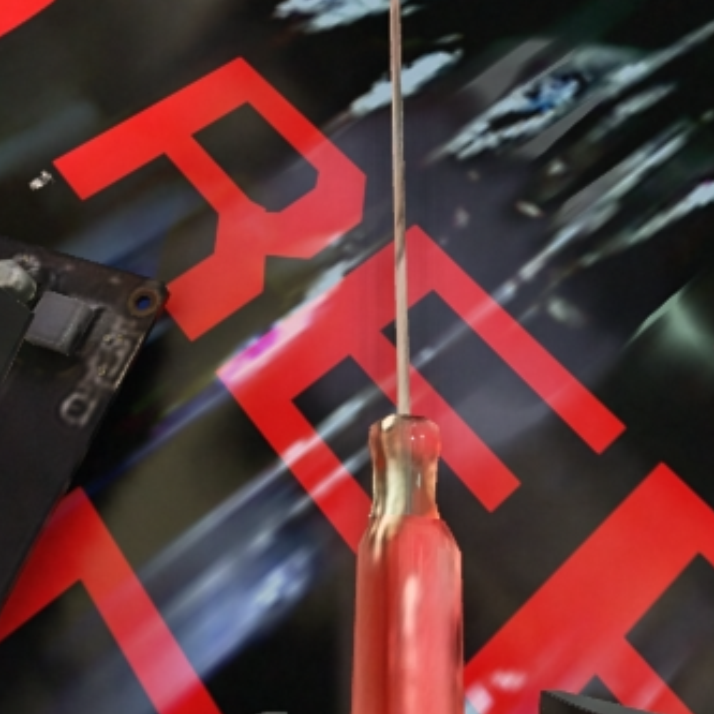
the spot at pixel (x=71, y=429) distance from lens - 12.4 centimetres
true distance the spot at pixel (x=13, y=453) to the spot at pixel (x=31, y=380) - 1.3 centimetres
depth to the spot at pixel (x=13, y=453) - 12.3 centimetres
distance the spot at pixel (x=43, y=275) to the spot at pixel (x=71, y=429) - 3.2 centimetres
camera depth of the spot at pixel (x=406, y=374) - 12.1 centimetres
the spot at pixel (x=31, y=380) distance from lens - 12.8 centimetres
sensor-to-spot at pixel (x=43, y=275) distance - 13.6 centimetres
